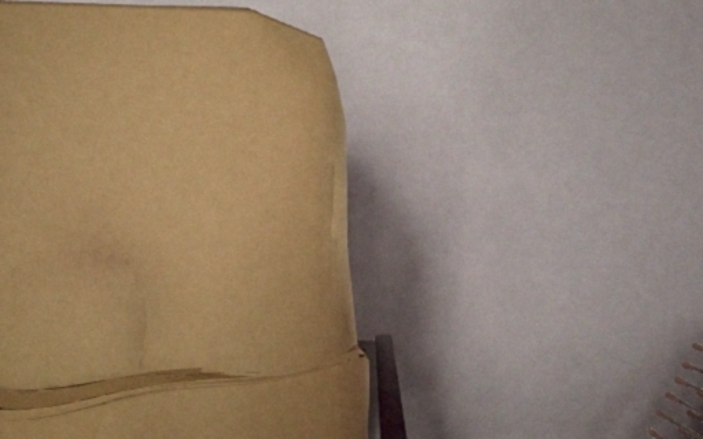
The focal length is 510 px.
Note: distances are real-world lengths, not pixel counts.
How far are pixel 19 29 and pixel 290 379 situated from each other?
0.07m

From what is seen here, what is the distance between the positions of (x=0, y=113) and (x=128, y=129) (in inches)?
0.71

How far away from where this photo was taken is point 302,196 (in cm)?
7.6

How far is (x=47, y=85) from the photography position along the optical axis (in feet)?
0.24

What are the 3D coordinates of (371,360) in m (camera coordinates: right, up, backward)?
(0.004, -0.028, -0.099)

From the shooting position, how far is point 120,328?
6.9cm

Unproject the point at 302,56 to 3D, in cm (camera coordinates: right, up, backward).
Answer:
(-0.8, 2.6, -8.1)

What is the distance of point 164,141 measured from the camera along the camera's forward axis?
0.07 meters

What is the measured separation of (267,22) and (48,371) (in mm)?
60

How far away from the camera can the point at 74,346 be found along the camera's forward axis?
6.9cm

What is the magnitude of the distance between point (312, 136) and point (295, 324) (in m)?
0.03

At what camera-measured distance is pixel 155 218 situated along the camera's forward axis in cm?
7.2

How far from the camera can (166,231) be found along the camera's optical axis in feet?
0.24

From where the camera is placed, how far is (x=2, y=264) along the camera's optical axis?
2.79 inches

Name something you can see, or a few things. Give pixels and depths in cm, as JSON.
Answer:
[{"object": "pink hairbrush", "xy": [699, 436], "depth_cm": 10.9}]
